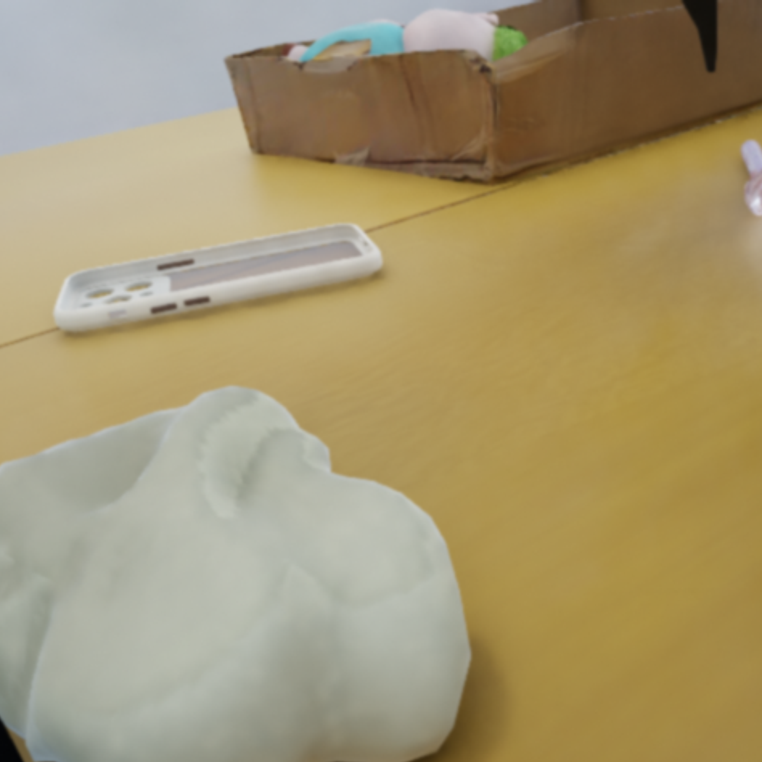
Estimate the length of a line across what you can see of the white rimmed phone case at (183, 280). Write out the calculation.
Physical size ≈ 15.7 cm
Edge pixels: (54, 306), (374, 244)
Size in pixels = √((374 − 54)² + (306 − 244)²) = 326 px
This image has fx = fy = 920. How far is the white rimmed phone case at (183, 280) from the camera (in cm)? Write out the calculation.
Distance from the camera = focal length × physical size ÷ size in pixels = 920 × 15.7 ÷ 326 = 44.3 cm
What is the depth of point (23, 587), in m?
0.17
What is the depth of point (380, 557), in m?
0.16
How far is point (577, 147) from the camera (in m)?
0.60
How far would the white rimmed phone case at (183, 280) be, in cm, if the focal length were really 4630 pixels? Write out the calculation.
Distance from the camera = focal length × physical size ÷ size in pixels = 4630 × 15.7 ÷ 326 = 223.0 cm
